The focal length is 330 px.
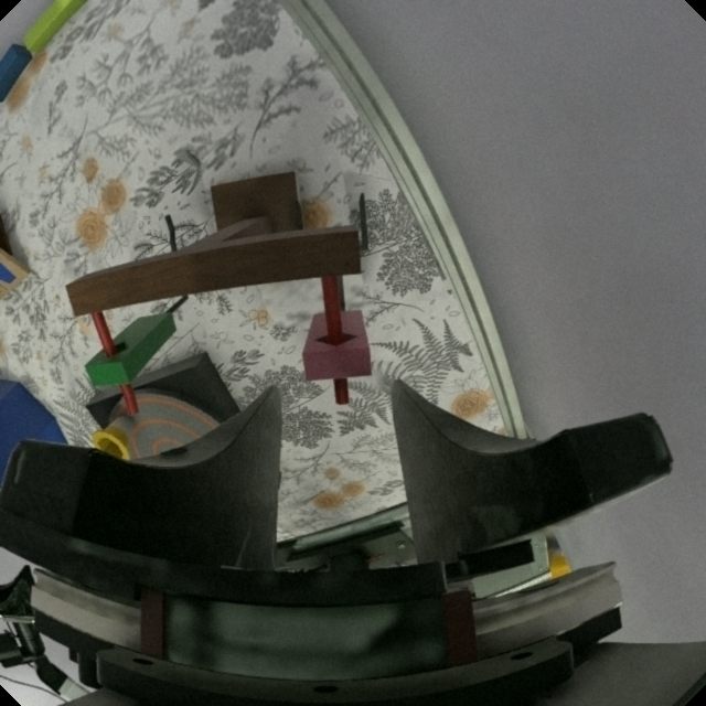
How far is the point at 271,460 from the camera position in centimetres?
11.9

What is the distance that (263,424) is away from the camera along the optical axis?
11.2cm

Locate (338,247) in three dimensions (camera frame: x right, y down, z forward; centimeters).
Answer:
(-0.5, -3.7, 11.3)

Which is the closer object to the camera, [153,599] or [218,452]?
[153,599]

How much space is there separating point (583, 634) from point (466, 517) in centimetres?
4.3

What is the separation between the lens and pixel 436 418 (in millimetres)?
95

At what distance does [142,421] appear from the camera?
287mm

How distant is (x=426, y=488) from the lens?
9.6cm

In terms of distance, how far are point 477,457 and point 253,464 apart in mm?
67

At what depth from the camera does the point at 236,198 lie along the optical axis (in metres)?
0.21

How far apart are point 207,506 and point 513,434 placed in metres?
0.45

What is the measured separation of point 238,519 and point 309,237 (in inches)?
3.61

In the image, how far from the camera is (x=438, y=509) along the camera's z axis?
0.08 metres

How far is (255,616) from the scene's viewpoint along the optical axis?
0.02 metres

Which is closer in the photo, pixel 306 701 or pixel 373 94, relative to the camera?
pixel 306 701

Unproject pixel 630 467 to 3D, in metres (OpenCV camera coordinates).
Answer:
(0.035, 0.014, 0.030)

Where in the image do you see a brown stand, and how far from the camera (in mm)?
[258, 231], 191 mm

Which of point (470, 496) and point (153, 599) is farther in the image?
point (470, 496)
